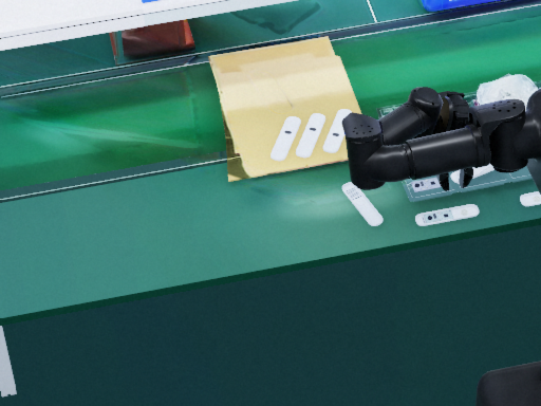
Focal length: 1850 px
Along the camera's viewing axis, the circuit board at x=433, y=182 is 440 cm out.
Judging by eye, the white remote back cover at x=319, y=120 is 454 cm from the camera.
The z-distance from the camera to the spot at pixel x=87, y=135 is 459 cm.
From the lens, the white remote case at x=471, y=210 is about 434 cm away.
From the viewpoint of this photo, the spot at pixel x=176, y=30 is 471 cm away.
Of the spot at pixel x=247, y=66 and the spot at pixel x=530, y=140, the lower depth value goes to the spot at pixel x=530, y=140.
The tan cardboard sheet at x=291, y=76 appears at a camera distance of 465 cm.
